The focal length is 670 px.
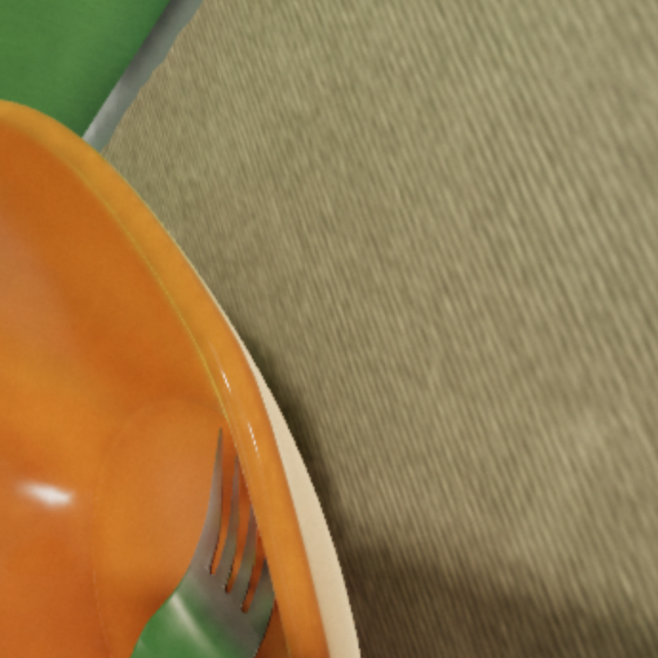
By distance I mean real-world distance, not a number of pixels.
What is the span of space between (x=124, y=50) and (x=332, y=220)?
0.085 m

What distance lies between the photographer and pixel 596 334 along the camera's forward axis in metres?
0.096

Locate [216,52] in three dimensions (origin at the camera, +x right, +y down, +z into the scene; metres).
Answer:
(-0.025, -0.061, 0.157)

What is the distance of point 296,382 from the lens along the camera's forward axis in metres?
0.139

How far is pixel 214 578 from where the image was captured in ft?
0.479

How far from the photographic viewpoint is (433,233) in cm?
11.6

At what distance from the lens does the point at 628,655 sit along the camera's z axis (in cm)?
9.1

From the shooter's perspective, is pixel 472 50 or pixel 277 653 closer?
pixel 472 50

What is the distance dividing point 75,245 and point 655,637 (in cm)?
11.4

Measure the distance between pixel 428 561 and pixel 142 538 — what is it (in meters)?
0.085

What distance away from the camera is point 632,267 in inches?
3.65

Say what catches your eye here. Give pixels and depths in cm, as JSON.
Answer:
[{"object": "silver fork", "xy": [208, 626], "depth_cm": 14.5}]

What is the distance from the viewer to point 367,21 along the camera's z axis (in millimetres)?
126

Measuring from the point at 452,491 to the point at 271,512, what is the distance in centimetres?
6.8

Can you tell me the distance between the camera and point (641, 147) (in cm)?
9.2

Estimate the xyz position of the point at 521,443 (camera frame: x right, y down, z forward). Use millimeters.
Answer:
(30, 18, 104)

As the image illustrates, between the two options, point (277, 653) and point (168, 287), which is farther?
point (277, 653)

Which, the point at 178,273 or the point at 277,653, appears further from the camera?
the point at 277,653
